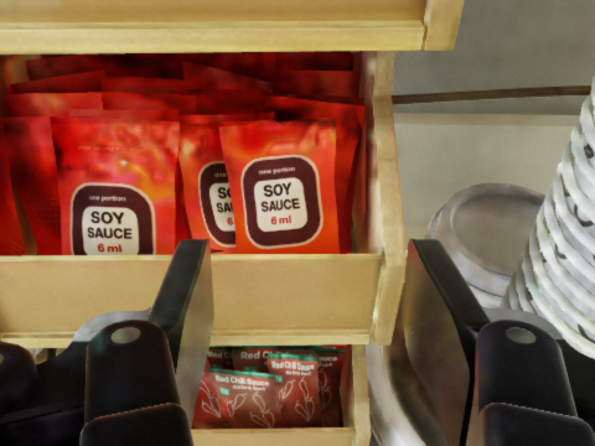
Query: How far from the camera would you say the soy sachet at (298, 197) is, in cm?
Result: ~21.1 centimeters
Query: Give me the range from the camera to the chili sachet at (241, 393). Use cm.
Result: ~28.6 centimeters
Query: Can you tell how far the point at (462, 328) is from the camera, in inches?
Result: ~3.6 inches
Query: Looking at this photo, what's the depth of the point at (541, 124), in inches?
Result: ~15.9 inches
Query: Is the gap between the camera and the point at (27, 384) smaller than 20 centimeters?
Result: yep
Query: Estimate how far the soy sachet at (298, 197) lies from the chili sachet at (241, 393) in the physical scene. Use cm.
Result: ~12.7 centimeters
